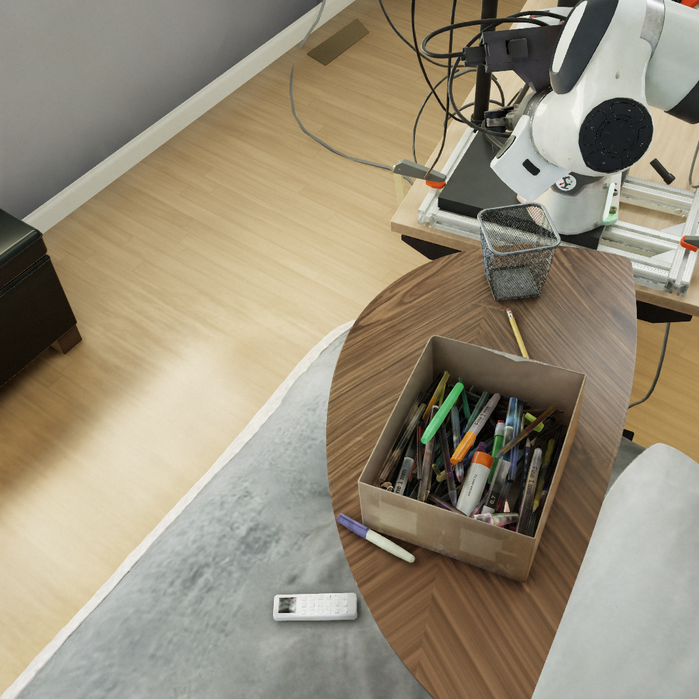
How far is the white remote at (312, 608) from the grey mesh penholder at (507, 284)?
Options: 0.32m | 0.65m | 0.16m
0.65m
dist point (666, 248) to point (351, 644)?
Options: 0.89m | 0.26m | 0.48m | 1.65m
0.89m
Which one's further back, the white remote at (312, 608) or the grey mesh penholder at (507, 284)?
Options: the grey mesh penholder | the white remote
the white remote
